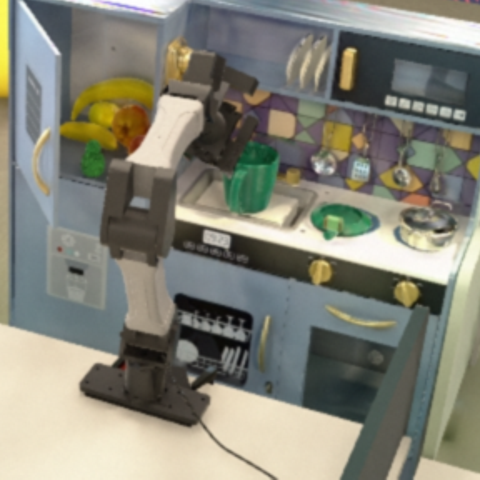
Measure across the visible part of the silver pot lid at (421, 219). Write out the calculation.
Actual size ≈ 9.2 cm
Edge pixels: (401, 215), (456, 226)
Size in pixels = √((456 - 401)² + (226 - 215)²) = 56 px
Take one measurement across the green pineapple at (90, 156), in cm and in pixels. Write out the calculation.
Actual size ≈ 6.0 cm
Edge pixels: (87, 143), (95, 176)
Size in pixels = √((95 - 87)² + (176 - 143)²) = 34 px
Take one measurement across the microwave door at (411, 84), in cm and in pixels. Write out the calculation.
Actual size ≈ 11.7 cm
Edge pixels: (406, 112), (419, 45)
Size in pixels = √((419 - 406)² + (112 - 45)²) = 68 px
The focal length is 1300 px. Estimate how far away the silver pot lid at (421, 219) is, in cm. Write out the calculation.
Depth = focal length × actual size / size in pixels = 1300 × 9.2 / 56 = 213.6 cm
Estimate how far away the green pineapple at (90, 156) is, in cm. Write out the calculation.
Depth = focal length × actual size / size in pixels = 1300 × 6.0 / 34 = 229.4 cm
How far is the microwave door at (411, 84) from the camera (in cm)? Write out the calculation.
Depth = focal length × actual size / size in pixels = 1300 × 11.7 / 68 = 223.7 cm
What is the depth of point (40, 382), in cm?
206.9
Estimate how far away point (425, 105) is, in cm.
210.7
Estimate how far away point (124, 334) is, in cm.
198.9
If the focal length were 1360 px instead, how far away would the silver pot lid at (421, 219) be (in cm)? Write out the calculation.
Depth = focal length × actual size / size in pixels = 1360 × 9.2 / 56 = 223.4 cm
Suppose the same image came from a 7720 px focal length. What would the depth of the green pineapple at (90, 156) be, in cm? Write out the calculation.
Depth = focal length × actual size / size in pixels = 7720 × 6.0 / 34 = 1362.4 cm
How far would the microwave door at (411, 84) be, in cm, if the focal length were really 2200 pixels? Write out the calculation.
Depth = focal length × actual size / size in pixels = 2200 × 11.7 / 68 = 378.5 cm
